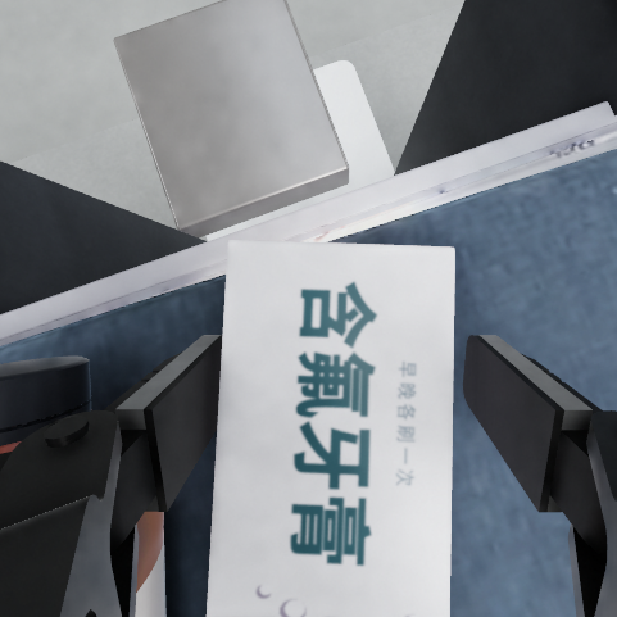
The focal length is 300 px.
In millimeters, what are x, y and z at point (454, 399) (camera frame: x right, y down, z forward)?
(59, 34, 113)

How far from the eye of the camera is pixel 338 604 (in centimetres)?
7.8

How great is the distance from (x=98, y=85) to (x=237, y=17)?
42.69 inches

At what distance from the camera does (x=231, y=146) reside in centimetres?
16.1

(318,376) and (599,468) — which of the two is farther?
(318,376)

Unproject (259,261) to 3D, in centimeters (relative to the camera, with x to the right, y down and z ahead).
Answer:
(-1.0, -1.3, 7.6)

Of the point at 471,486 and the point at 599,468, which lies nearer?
the point at 599,468

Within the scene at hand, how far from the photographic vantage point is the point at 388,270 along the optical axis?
7.2cm

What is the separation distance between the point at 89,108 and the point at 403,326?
124.1cm

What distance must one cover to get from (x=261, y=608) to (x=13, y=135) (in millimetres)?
1359

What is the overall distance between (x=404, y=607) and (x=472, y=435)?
59 mm

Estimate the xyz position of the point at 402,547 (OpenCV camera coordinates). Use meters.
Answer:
(0.024, 0.056, 0.075)

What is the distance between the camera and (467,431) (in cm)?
11.3

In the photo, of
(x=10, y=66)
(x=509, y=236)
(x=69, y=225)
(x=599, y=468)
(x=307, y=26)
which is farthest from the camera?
(x=10, y=66)

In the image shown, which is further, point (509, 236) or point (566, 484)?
point (509, 236)

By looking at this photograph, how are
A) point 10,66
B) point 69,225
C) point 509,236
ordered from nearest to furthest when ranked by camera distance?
1. point 509,236
2. point 69,225
3. point 10,66

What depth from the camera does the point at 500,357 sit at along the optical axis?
68mm

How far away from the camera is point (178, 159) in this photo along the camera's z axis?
166 mm

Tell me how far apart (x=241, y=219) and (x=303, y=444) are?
0.461 ft

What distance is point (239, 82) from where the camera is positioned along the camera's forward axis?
0.521ft

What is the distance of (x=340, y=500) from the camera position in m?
0.077

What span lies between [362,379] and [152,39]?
0.706ft

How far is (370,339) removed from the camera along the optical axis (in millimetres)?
73
